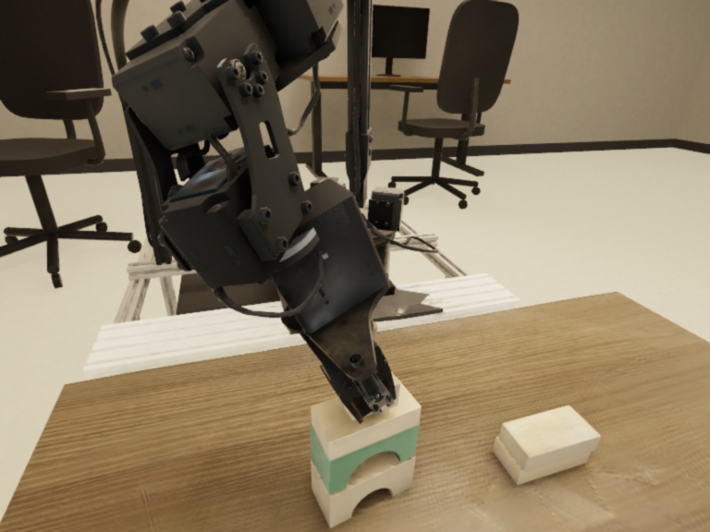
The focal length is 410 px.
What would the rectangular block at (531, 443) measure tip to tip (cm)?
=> 6.2
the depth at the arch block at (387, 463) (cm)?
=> 25.8
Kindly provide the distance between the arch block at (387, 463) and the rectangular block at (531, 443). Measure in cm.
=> 9.9
